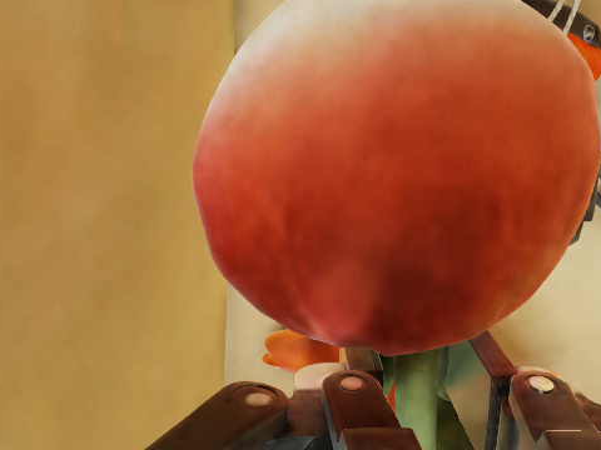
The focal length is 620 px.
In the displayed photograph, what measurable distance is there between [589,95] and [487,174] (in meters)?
0.03

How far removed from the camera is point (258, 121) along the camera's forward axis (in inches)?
4.46

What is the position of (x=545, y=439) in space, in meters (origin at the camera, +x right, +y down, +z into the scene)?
(0.038, 0.034, 0.099)

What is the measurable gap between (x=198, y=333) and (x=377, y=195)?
0.16 m

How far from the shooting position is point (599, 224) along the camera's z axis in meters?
0.24

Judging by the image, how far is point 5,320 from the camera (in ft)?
0.41

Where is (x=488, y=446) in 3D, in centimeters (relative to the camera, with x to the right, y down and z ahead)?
(4.0, 4.7, 13.3)

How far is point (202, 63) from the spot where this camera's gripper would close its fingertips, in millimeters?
115

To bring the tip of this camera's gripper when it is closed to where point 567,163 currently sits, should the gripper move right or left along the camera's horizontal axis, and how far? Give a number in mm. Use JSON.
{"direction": "right", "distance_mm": 20}

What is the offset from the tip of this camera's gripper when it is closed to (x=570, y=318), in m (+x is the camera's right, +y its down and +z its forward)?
(0.081, 0.006, 0.086)

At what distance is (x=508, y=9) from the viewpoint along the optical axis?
0.11 m

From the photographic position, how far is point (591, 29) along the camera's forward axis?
0.586 feet

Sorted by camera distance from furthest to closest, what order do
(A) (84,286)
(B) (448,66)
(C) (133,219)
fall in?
(C) (133,219) > (A) (84,286) > (B) (448,66)

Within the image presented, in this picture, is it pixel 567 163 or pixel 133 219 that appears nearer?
pixel 567 163

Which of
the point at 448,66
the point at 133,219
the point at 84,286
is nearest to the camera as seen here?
the point at 448,66

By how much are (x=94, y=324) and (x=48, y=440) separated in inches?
1.18

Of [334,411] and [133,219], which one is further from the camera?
[133,219]

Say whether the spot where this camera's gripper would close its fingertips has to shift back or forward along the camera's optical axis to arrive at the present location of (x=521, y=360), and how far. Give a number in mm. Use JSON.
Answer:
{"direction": "forward", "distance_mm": 99}

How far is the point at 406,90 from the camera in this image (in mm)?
105

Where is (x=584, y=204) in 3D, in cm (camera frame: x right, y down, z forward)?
(5.5, -0.4, 12.1)

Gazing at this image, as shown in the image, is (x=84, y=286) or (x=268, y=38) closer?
(x=268, y=38)

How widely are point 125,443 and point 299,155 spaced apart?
0.13 meters

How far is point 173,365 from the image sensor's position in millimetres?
228

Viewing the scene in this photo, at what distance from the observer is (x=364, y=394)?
0.381 ft

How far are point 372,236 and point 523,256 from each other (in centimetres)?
2.8

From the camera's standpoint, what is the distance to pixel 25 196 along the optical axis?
126mm
